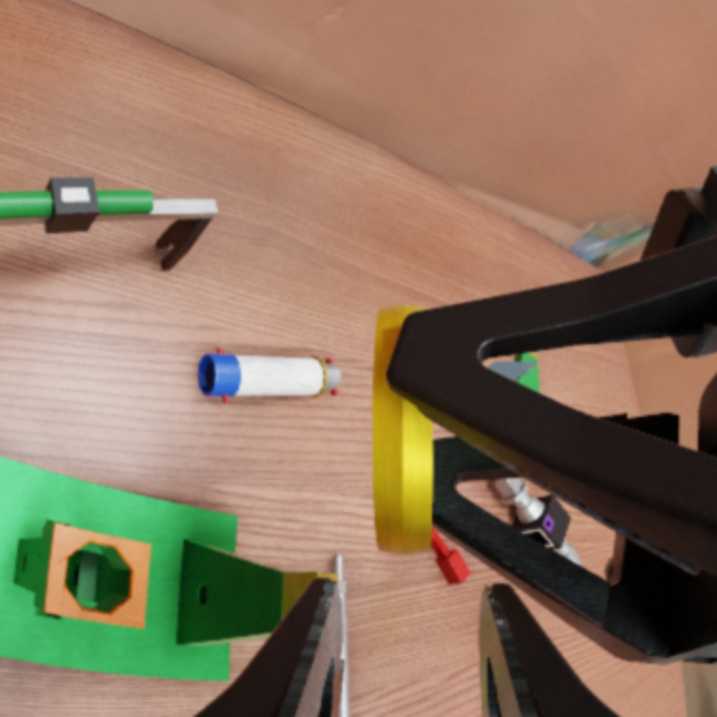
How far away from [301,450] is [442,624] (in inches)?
8.03

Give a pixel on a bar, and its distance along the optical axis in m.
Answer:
(54,207), 0.284 m

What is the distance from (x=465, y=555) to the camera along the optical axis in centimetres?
54.3

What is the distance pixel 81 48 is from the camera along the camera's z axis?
42.2 centimetres

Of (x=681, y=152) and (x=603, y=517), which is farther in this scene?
(x=681, y=152)

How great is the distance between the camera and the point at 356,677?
0.427 metres

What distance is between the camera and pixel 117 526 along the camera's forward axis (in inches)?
13.26

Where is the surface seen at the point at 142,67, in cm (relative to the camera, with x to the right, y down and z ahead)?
(-19.4, -24.5, 46.0)

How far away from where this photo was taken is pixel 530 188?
28.70 inches

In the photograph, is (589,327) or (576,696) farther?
(589,327)

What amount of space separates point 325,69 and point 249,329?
26.5cm

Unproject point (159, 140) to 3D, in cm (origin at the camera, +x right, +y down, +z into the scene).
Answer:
(-16.7, -17.4, 45.6)

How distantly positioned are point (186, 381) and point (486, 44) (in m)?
0.399

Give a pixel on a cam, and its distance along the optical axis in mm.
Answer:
(404, 528), 104 mm

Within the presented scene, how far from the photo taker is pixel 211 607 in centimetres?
31.2

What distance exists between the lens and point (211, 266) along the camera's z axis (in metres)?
0.459

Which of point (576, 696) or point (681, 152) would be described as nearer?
point (576, 696)

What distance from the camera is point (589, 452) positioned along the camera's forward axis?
0.267 ft

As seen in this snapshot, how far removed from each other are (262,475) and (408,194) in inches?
14.50
